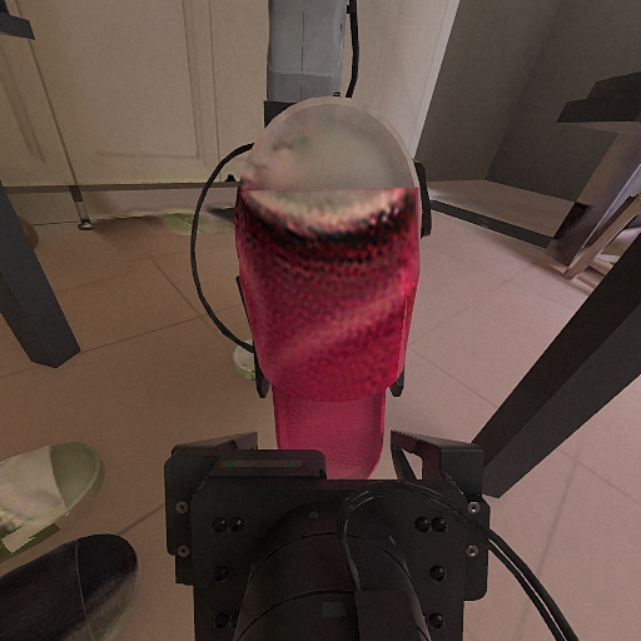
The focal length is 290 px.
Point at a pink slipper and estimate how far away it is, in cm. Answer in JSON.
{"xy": [316, 329], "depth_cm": 12.5}
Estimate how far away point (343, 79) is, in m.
1.080
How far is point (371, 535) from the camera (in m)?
0.093
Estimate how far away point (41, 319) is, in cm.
38.6
